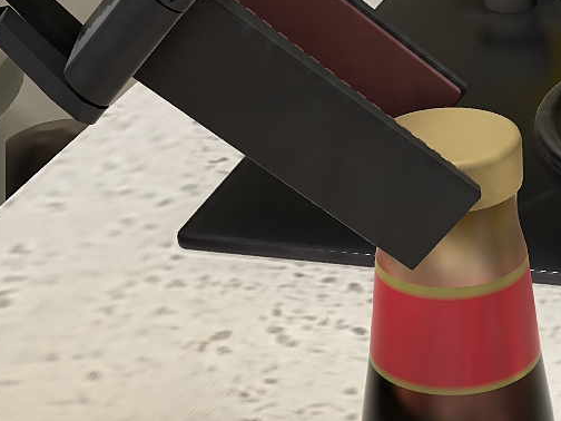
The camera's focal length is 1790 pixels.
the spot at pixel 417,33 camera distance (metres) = 0.986
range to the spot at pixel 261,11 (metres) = 0.412
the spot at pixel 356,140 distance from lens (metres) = 0.362
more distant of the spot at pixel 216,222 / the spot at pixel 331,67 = spot at pixel 216,222
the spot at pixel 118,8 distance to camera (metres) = 0.329
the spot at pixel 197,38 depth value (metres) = 0.351
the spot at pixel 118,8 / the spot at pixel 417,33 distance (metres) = 0.668
